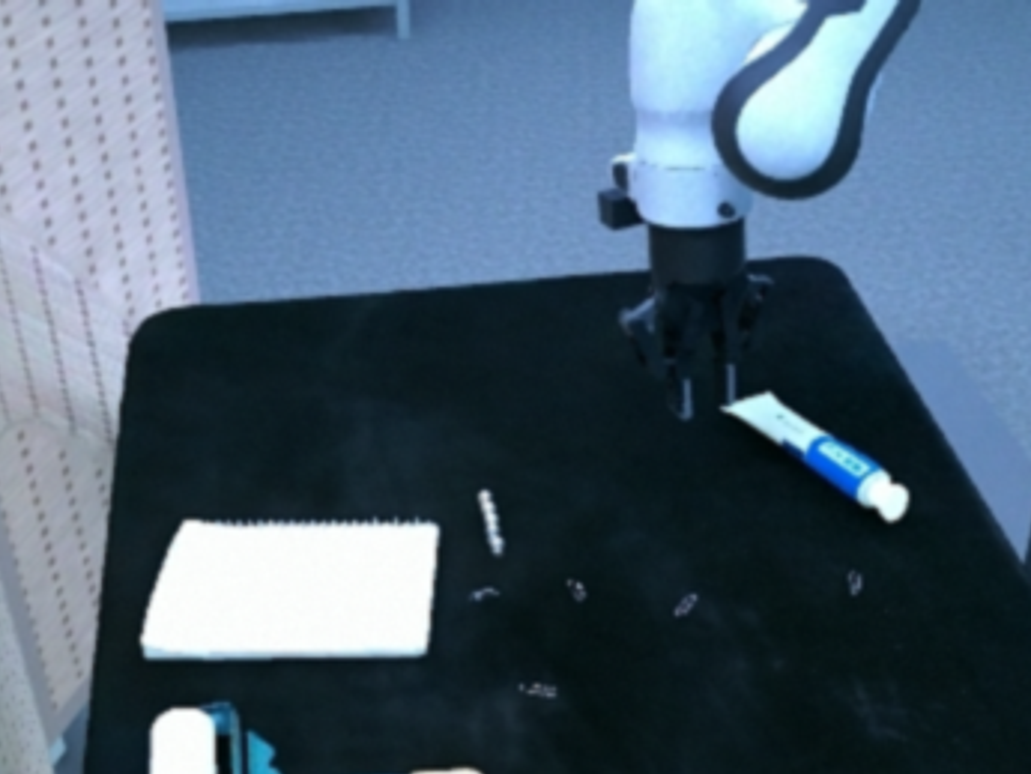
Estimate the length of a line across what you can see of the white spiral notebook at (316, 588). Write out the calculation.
Actual size ~ 21.5 cm
Endpoints: (155, 588), (433, 588)
Apparent size = 433 - 155 = 278 px
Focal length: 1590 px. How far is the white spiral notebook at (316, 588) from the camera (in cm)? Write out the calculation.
Depth = focal length * actual size / apparent size = 1590 * 21.5 / 278 = 123.0 cm
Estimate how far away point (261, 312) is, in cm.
157.2
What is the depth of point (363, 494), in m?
1.335
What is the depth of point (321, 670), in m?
1.166
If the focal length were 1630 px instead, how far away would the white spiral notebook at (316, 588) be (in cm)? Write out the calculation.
Depth = focal length * actual size / apparent size = 1630 * 21.5 / 278 = 126.1 cm
